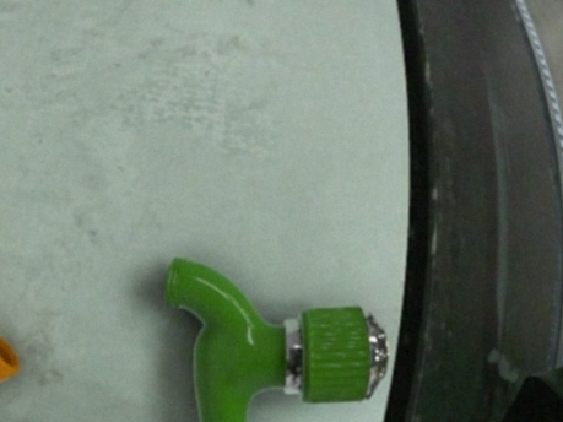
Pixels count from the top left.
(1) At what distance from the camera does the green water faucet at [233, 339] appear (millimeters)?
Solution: ~115 mm.
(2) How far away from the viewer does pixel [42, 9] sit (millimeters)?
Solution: ~146 mm.
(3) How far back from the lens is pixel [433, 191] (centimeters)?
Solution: ~17.1 cm.
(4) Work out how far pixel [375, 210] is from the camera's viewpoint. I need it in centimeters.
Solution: ~16.3 cm.
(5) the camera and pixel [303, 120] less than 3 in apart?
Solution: No.
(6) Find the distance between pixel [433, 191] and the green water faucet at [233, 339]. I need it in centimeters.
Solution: ~12.6 cm.
